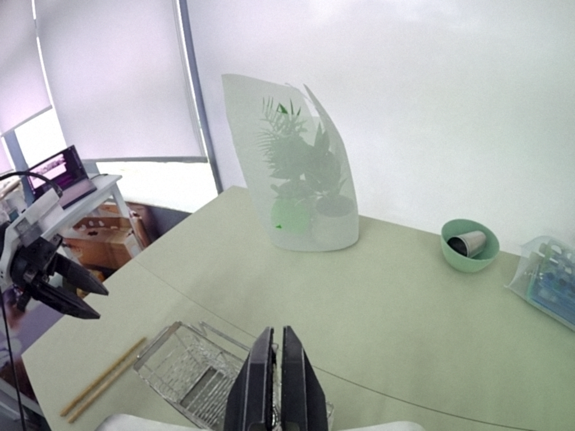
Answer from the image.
Q1. please estimate depth for the bagged potted plant at (x=282, y=186)
A1. 17.7 inches

Q2. For the log: distance between the silver wire basket at (x=194, y=404) and the wooden chopstick at (x=109, y=381)?
A2. 6.9 inches

Q3. Estimate depth: the wooden chopstick at (x=109, y=381).
A3. 13.2 inches

Q4. Point (x=283, y=322) from the bagged potted plant at (x=282, y=186), distance?
A4. 9.0 inches

